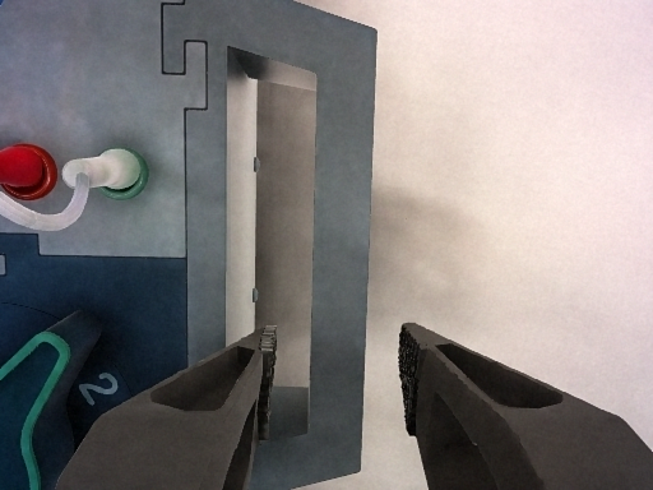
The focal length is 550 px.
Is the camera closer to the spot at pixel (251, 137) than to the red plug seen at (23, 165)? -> No.
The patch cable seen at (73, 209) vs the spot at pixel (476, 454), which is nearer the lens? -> The patch cable seen at (73, 209) is closer.
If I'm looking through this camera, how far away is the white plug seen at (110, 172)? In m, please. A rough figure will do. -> About 0.12 m.
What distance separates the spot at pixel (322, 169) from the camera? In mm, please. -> That's 139 mm.
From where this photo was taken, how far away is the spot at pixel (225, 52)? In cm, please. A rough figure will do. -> It's 13 cm away.
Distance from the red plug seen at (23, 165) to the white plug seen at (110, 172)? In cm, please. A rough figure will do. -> 3 cm
